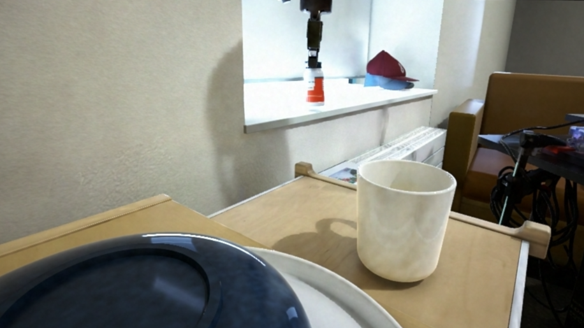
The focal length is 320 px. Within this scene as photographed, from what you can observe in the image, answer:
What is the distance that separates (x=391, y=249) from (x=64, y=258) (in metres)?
0.230

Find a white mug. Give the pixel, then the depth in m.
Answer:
(386, 211), 0.271 m

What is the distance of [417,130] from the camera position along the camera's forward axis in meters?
1.376

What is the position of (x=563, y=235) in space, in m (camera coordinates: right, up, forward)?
(0.501, -0.131, 0.553)

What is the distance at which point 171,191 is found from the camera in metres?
0.520

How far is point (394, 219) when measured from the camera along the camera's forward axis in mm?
270

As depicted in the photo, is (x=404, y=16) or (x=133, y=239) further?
(x=404, y=16)

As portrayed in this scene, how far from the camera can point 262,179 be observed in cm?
67.5

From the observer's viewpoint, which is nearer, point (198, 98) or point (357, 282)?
point (357, 282)

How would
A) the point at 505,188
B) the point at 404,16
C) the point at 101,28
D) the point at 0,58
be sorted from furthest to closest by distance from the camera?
the point at 404,16 > the point at 505,188 > the point at 101,28 > the point at 0,58

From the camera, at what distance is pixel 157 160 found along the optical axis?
1.607ft

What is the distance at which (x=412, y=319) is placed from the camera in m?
0.214

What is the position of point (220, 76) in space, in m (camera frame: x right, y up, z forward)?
(-0.117, 0.149, 0.540)

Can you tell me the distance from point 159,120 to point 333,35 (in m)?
1.130

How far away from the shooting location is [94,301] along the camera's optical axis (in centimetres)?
13.0

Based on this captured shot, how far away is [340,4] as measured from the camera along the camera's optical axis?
1392 mm

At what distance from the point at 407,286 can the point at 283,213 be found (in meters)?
0.188

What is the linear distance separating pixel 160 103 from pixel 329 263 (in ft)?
1.073
